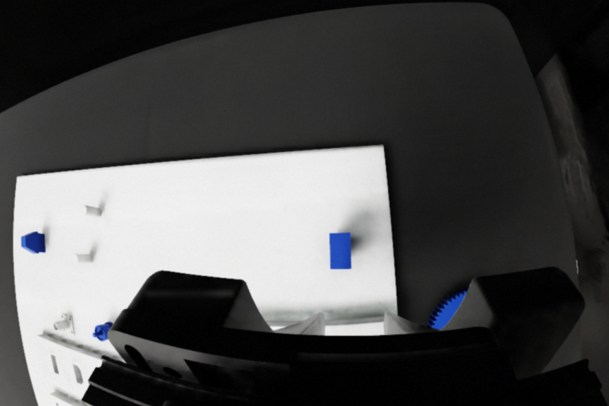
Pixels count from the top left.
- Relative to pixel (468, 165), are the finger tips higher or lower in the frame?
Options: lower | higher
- lower
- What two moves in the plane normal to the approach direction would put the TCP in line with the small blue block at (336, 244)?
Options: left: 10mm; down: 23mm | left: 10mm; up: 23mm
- left: 10mm; up: 23mm
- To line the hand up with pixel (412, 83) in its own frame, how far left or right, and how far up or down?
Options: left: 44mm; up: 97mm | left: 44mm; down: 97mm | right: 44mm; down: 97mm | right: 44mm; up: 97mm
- right: 44mm; up: 97mm
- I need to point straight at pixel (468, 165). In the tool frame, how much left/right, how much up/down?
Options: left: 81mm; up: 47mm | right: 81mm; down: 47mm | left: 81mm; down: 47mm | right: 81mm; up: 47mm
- right: 81mm; up: 47mm
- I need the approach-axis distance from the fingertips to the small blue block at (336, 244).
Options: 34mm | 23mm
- 34mm
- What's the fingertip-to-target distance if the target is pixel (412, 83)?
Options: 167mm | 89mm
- 167mm
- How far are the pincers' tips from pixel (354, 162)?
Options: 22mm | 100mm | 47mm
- 100mm
